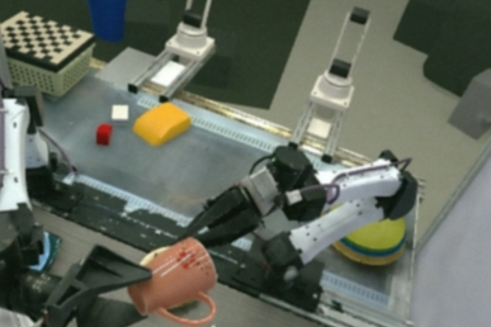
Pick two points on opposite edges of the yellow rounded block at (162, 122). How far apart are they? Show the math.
Physical size ≈ 14.4 cm
Opposite edges: (139, 136), (182, 111)
Size in the image = √((182 − 139)² + (136 − 111)²) = 50 px
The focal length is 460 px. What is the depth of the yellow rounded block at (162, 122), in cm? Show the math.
Depth = focal length × physical size / size in the image = 460 × 14.4 / 50 = 132.5 cm
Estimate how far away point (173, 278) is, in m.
0.607
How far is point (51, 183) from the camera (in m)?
1.085
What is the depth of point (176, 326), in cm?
92.7
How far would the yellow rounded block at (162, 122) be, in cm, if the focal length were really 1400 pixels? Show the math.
Depth = focal length × physical size / size in the image = 1400 × 14.4 / 50 = 403.2 cm
